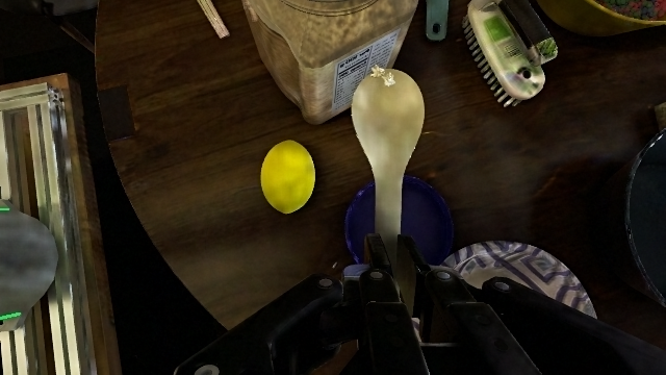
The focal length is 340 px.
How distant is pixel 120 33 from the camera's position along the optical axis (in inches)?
13.13

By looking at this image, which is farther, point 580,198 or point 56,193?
point 56,193

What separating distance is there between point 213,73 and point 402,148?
0.766ft

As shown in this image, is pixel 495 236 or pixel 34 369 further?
pixel 34 369

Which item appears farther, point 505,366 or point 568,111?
point 568,111

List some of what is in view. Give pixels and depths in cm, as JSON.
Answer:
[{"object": "yellow bowl", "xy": [577, 11], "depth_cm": 30.7}, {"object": "lemon", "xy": [281, 173], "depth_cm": 27.1}, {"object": "scrub brush", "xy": [518, 74], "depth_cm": 31.0}, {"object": "small teal measuring cup", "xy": [437, 8], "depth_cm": 33.5}]

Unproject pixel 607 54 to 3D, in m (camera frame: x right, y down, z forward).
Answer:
(0.279, -0.135, 0.349)

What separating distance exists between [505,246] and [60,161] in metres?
0.620

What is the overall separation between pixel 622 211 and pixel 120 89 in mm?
441

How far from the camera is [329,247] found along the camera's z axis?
30.8cm

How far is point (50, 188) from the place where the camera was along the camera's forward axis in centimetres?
51.4

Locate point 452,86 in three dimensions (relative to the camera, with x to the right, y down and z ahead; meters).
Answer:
(0.117, -0.099, 0.337)

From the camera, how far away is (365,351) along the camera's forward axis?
90 millimetres

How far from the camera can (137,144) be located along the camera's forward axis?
317 millimetres

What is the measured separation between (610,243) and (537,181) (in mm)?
75

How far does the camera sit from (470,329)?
0.088 metres

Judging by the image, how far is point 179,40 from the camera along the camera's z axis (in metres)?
0.335

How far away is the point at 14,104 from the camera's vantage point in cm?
53.0
